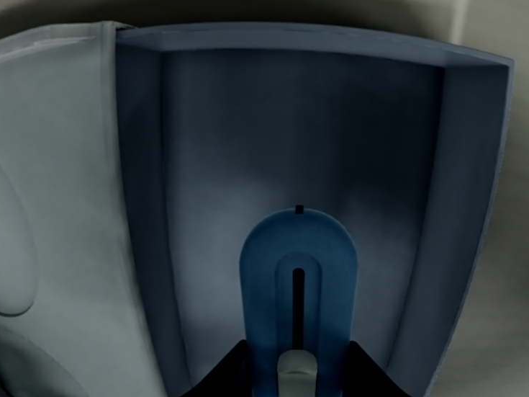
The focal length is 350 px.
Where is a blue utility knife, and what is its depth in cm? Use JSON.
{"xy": [316, 288], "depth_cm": 8.5}
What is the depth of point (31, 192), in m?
0.105
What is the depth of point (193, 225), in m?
0.174
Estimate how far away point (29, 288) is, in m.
0.125
